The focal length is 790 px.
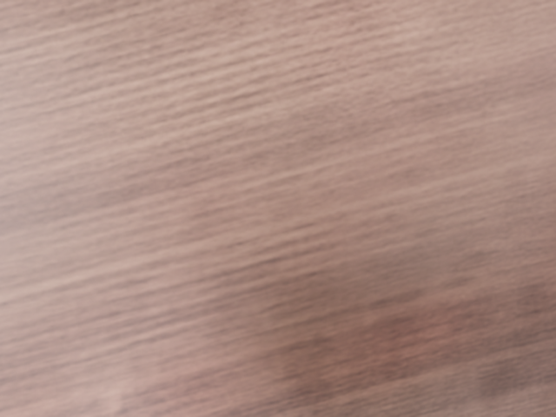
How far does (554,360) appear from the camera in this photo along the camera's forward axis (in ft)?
0.610

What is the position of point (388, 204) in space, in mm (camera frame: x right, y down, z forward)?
(24, -1, 169)

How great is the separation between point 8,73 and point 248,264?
0.201ft

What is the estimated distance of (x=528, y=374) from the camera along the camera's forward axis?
186mm

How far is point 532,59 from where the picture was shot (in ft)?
0.545

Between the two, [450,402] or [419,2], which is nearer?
[419,2]

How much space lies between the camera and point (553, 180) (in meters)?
0.174

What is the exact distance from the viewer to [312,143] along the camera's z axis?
6.41 inches

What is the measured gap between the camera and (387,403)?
7.14 inches

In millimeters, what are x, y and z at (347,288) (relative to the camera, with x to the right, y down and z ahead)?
(15, 17, 172)

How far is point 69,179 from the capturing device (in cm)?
15.6

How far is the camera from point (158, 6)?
0.151 meters

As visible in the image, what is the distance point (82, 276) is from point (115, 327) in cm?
1.3

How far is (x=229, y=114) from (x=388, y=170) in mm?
36

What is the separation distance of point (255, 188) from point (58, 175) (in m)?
0.040

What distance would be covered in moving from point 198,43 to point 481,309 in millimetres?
86

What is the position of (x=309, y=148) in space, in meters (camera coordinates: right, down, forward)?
(0.007, -0.012, 0.163)

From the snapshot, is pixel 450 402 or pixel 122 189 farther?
pixel 450 402

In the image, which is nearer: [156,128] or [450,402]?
[156,128]

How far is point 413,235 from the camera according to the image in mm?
172
